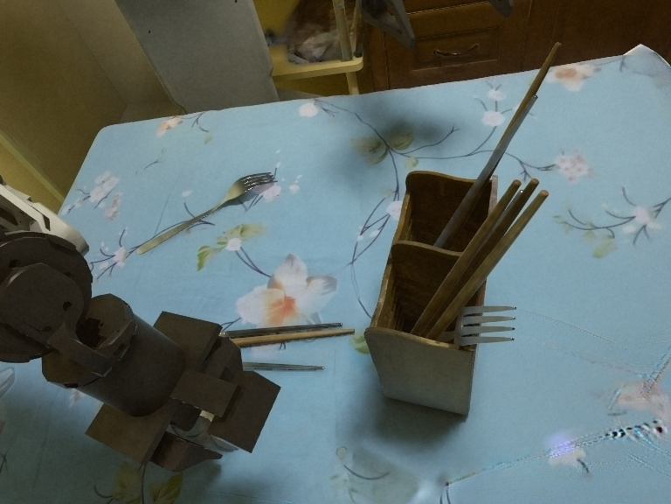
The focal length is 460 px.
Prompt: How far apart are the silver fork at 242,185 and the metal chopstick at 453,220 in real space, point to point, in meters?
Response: It's about 0.304 metres.

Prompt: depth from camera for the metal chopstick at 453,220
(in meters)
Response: Looks like 0.368 metres.

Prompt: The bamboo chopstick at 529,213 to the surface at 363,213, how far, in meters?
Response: I get 0.326 metres.

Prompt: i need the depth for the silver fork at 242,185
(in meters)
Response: The camera is 0.579 metres from the silver fork at 242,185.

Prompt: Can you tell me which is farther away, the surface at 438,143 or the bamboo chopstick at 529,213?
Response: The surface at 438,143, I'd say.

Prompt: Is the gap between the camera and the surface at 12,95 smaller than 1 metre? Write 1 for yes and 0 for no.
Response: 0

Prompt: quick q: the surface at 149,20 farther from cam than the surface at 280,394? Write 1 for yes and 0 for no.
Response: 1

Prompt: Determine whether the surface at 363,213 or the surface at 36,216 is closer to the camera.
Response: The surface at 36,216 is in front.

